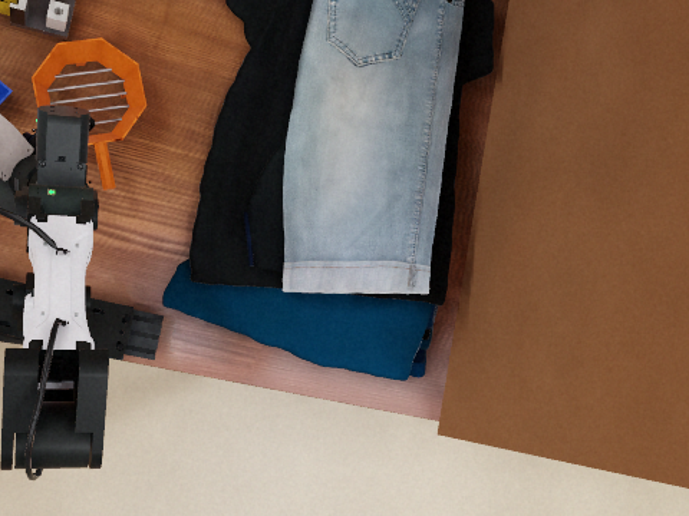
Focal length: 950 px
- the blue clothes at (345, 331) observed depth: 132 centimetres
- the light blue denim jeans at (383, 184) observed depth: 130 centimetres
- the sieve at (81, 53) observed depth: 124 centimetres
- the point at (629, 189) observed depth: 106 centimetres
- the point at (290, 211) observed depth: 129 centimetres
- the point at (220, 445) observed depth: 202 centimetres
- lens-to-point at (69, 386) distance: 88 centimetres
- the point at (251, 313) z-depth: 130 centimetres
